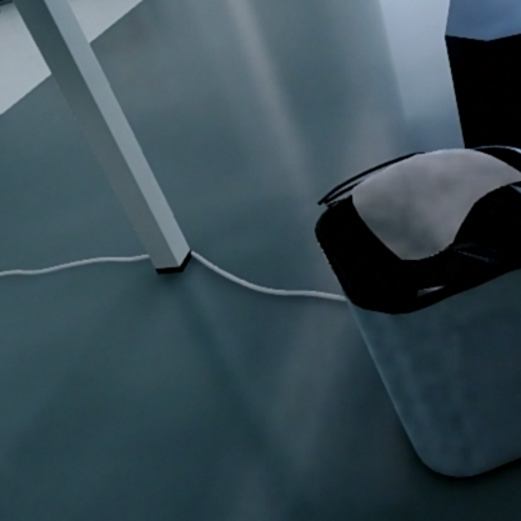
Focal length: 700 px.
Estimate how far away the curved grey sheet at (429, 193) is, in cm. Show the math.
Actual size ≈ 13.5 cm
Endpoints: (377, 236), (480, 152)
Size in pixels = sqrt((480 - 377)^2 + (236 - 152)^2) = 133 px
Distance from the camera = focal length * actual size / size in pixels = 700 * 13.5 / 133 = 71.1 cm
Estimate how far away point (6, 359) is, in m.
1.171
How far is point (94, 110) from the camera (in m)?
1.049
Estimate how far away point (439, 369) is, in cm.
60.4
